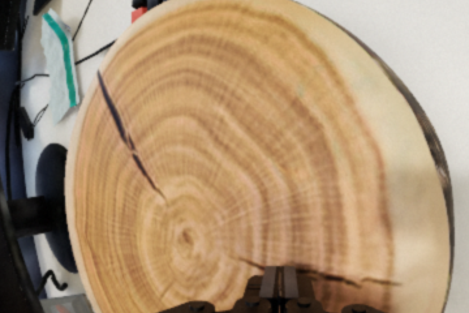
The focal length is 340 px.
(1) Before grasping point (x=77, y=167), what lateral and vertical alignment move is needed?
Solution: Left: 7.4 in, up: 1.9 in
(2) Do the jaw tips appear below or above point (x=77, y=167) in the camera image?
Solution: Below
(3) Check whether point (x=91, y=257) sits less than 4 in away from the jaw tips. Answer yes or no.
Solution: No
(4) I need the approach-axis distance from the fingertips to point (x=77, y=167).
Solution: 5.0 in
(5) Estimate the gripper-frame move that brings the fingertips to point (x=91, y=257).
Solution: Left: 6.9 in, down: 1.4 in, forward: 4.7 in
